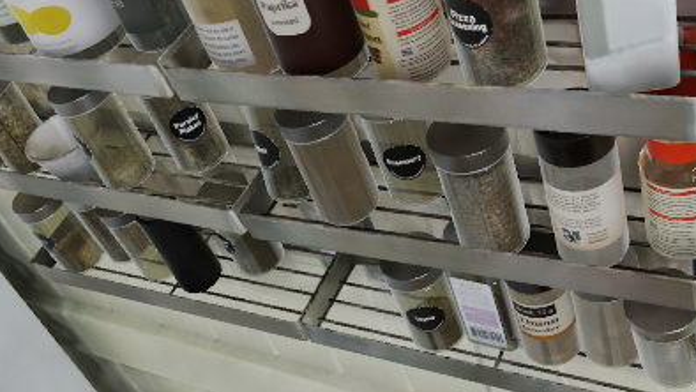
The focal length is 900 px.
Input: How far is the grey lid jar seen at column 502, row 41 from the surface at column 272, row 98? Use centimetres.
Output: 14.3 cm
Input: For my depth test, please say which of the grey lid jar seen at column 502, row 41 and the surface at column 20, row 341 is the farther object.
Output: The surface at column 20, row 341
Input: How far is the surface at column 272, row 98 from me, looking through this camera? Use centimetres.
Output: 50.8 cm
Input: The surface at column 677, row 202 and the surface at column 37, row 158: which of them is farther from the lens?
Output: The surface at column 37, row 158
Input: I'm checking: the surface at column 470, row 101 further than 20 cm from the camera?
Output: Yes
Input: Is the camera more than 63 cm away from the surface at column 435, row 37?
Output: No
